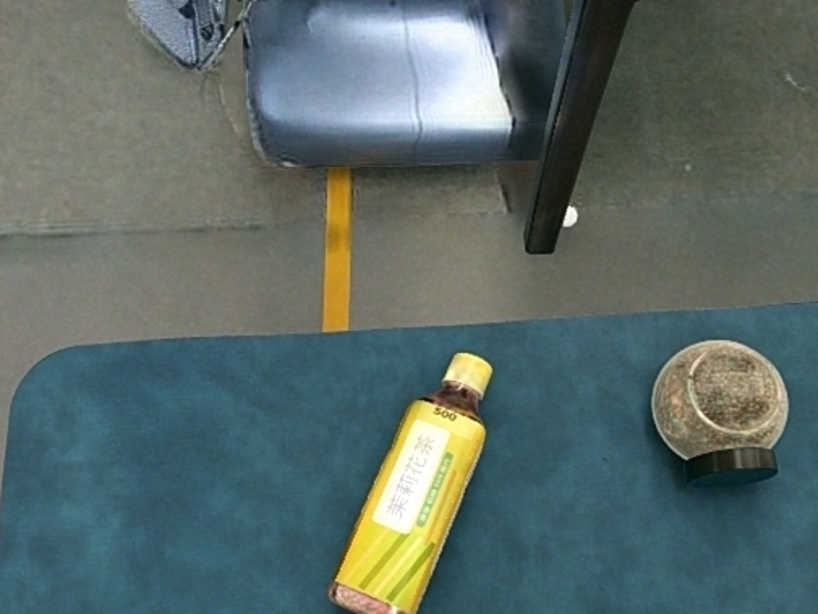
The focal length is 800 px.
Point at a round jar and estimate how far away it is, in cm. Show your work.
Location: (752, 407)
Edge pixels: (651, 406), (785, 388)
Apparent size = √((785 − 651)² + (406 − 388)²) = 135 px
Real size ≈ 9.4 cm
Depth = focal length × real size ÷ apparent size = 800 × 9.4 ÷ 135 = 55.7 cm
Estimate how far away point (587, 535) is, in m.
0.603
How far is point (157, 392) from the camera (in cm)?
63.5
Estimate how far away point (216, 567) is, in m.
0.591
